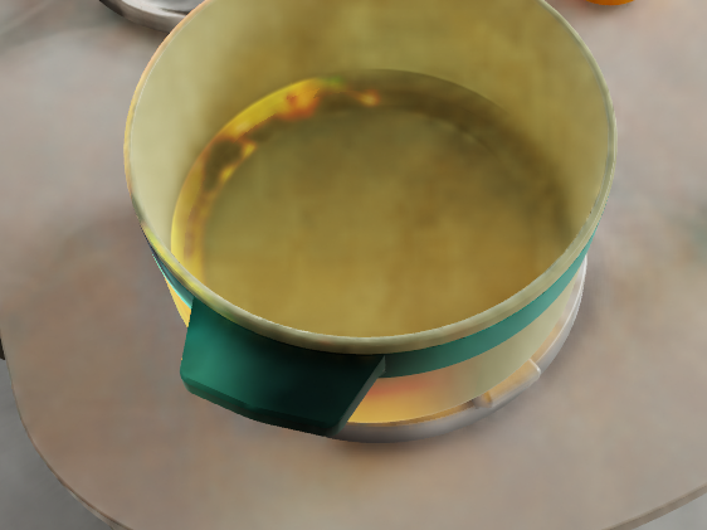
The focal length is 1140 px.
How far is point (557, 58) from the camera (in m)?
0.31
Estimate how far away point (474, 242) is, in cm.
33.9
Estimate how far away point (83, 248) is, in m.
0.38
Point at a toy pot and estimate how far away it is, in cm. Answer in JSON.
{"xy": [364, 166], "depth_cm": 35.5}
